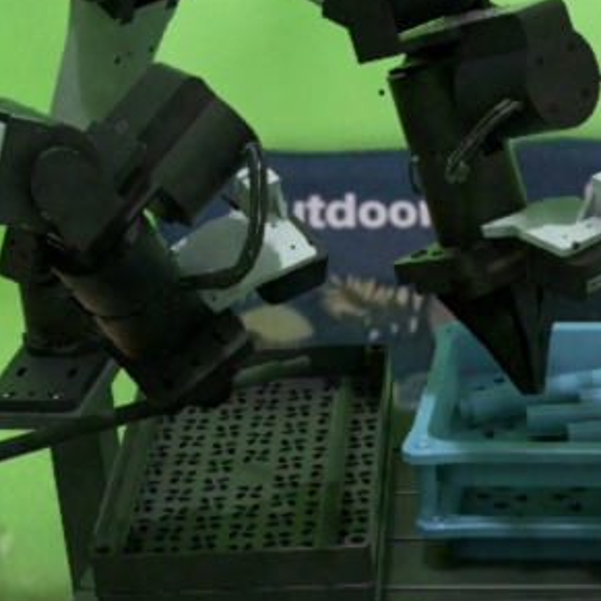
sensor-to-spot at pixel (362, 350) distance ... 1.62m
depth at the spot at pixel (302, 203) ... 2.12m
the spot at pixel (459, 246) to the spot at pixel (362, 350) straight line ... 0.29m
